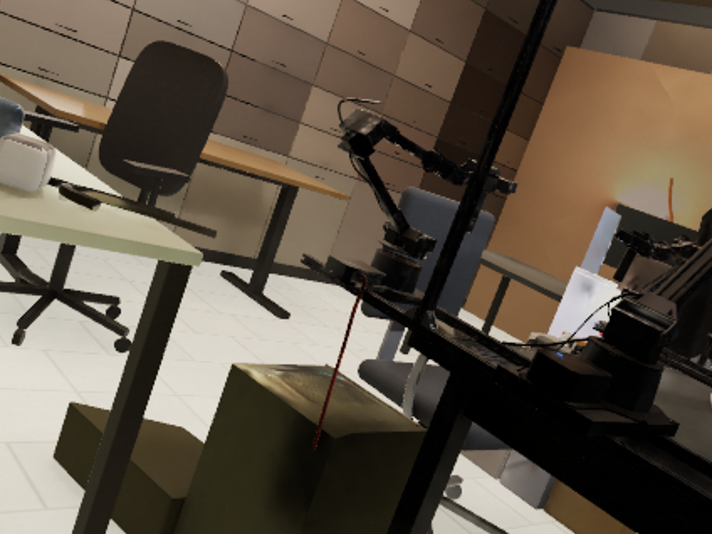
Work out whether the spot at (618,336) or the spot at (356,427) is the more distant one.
spot at (356,427)
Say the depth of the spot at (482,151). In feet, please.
4.3
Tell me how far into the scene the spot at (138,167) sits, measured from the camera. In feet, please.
8.6
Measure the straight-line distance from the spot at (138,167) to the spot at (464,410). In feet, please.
5.5
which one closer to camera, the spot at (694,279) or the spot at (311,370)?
spot at (694,279)
